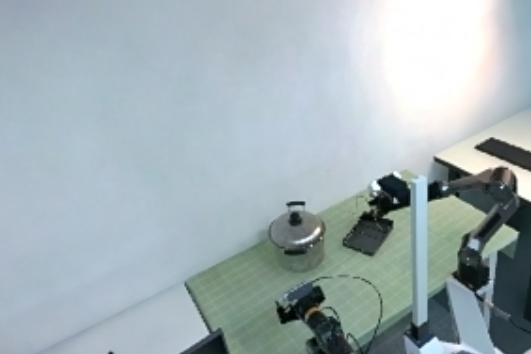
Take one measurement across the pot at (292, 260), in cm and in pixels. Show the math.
True span ≈ 19.7 cm
Opposite edges: (274, 259), (325, 252)
Span in pixels = sqrt((325 - 274)^2 + (259 - 252)^2) = 51 px
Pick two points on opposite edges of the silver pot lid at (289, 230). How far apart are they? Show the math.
True span ≈ 20.7 cm
Opposite edges: (269, 230), (323, 230)
Span in pixels = 323 - 269 = 54 px
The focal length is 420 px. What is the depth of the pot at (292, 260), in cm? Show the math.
Distance from the camera = focal length * true span / span in pixels = 420 * 19.7 / 51 = 162.2 cm
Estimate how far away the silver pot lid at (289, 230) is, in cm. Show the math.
Distance from the camera = focal length * true span / span in pixels = 420 * 20.7 / 54 = 161.0 cm
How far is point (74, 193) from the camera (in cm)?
133.4
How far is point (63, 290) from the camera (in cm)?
142.1
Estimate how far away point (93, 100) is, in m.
1.272
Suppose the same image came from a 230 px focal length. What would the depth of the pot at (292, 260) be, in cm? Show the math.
Distance from the camera = focal length * true span / span in pixels = 230 * 19.7 / 51 = 88.8 cm
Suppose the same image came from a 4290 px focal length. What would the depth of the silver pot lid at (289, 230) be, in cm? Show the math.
Distance from the camera = focal length * true span / span in pixels = 4290 * 20.7 / 54 = 1644.5 cm
